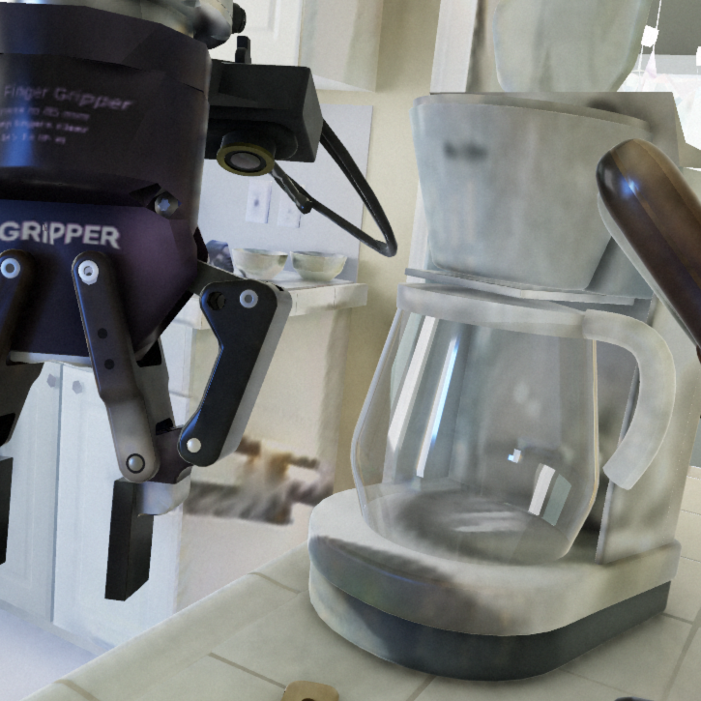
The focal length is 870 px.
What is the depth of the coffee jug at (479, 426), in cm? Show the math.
True size: about 16.4 cm
Opposite edges: (363, 404), (652, 459)
Size in the image = sqrt((652 - 363)^2 + (459 - 404)^2) = 294 px
Depth = focal length * true size / size in the image = 870 * 16.4 / 294 = 48.5 cm
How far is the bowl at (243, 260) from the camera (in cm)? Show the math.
True size: about 11.7 cm
Opposite edges: (235, 263), (285, 263)
Size in the image = 285 - 235 = 50 px
Depth = focal length * true size / size in the image = 870 * 11.7 / 50 = 203.6 cm
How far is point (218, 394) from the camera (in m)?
0.260
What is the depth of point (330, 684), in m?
0.454
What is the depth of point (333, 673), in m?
0.464
